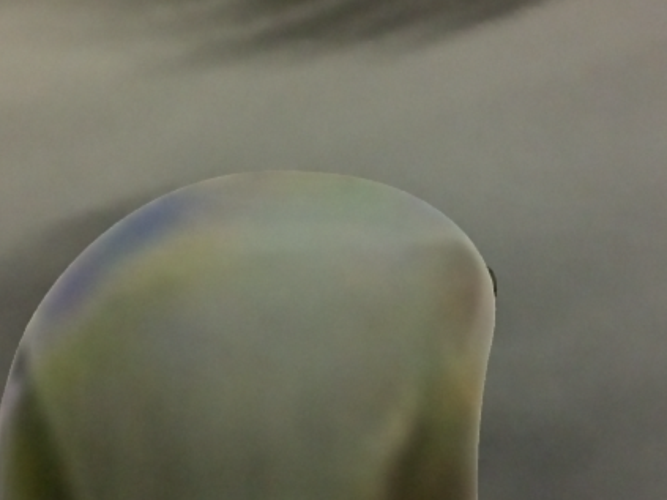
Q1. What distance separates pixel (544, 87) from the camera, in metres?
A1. Approximately 0.172 m.

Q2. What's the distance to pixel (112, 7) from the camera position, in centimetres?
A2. Its depth is about 16.1 cm.

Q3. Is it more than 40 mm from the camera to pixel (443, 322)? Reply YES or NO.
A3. YES

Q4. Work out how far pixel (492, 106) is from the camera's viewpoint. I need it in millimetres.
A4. Looks like 171 mm.

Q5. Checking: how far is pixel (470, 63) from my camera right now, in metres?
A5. I'd say 0.171 m.

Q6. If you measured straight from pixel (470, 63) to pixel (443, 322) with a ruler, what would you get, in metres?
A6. Somewhere around 0.102 m.

